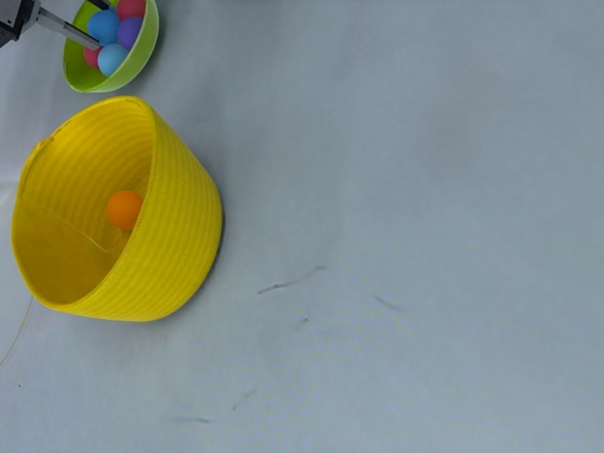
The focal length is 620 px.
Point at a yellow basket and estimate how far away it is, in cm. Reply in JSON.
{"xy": [117, 151], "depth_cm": 63.6}
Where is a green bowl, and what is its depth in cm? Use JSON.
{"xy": [73, 53], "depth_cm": 77.2}
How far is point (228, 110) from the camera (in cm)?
62.2
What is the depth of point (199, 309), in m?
0.57
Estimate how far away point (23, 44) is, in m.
0.97
